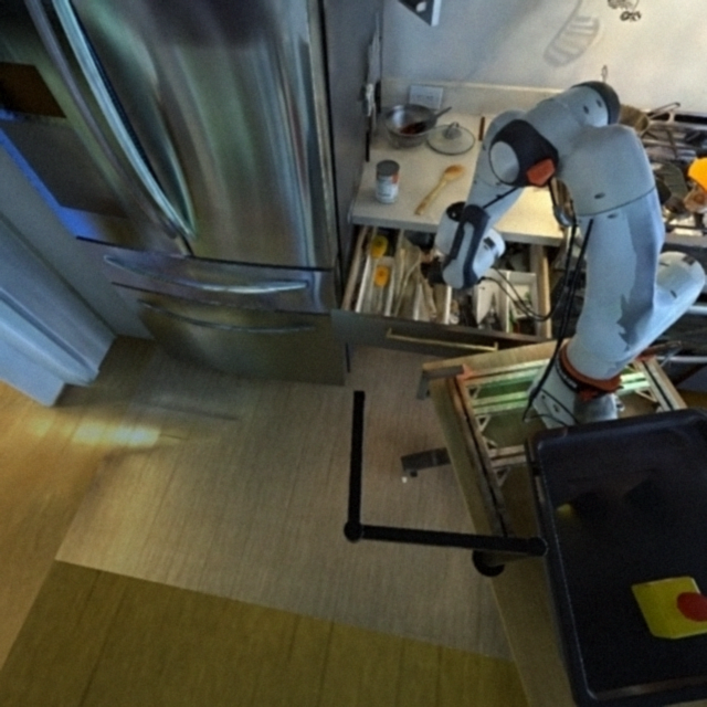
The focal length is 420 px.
**Question:** The glass pot lid seen at (441, 135) is how far from the camera?
[A] 3.93 meters
[B] 2.45 meters
[C] 6.29 meters
[D] 1.53 meters
**Answer:** D

**Question:** Let me know the depth of the surface at (678, 433).
[A] 1.57 meters
[B] 5.94 meters
[C] 0.81 meters
[D] 3.05 meters
**Answer:** C

**Question:** Depth reading at the surface at (334, 296)?
[A] 0.90 meters
[B] 2.22 meters
[C] 1.42 meters
[D] 0.58 meters
**Answer:** C

**Question:** I'd like the distance from the camera to the surface at (171, 172).
[A] 1.57 meters
[B] 1.07 meters
**Answer:** B

**Question:** How far into the scene is the surface at (550, 552), counting from the camera?
[A] 0.68 meters
[B] 1.24 meters
[C] 2.23 meters
[D] 4.04 meters
**Answer:** A

